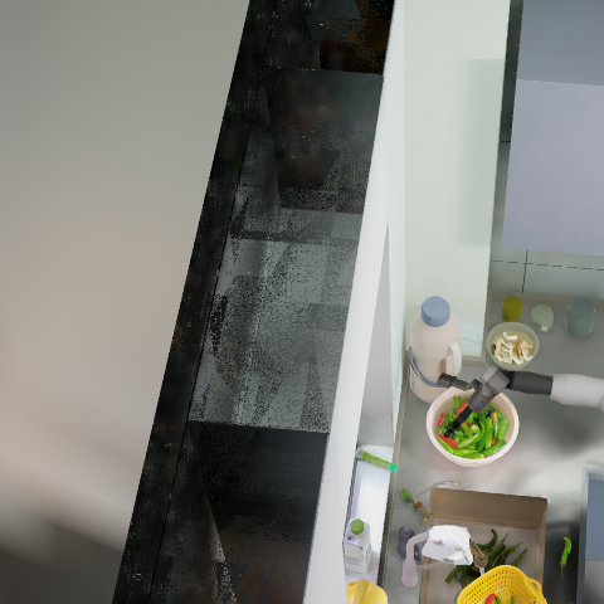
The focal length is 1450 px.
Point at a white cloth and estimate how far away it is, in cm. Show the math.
Location: (446, 542)
Endpoints: (426, 541), (471, 547)
Size in the image = sqrt((471 - 426)^2 + (547 - 541)^2) = 45 px
Physical size: about 12.9 cm
Distance from the camera = focal length * physical size / size in the image = 1450 * 12.9 / 45 = 415.7 cm
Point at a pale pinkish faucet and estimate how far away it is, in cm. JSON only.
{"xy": [413, 579], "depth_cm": 423.4}
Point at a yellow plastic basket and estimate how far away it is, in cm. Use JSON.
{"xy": [536, 593], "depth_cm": 416.3}
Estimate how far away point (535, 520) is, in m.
4.548
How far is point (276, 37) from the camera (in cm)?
318.7
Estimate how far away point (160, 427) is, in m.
2.653
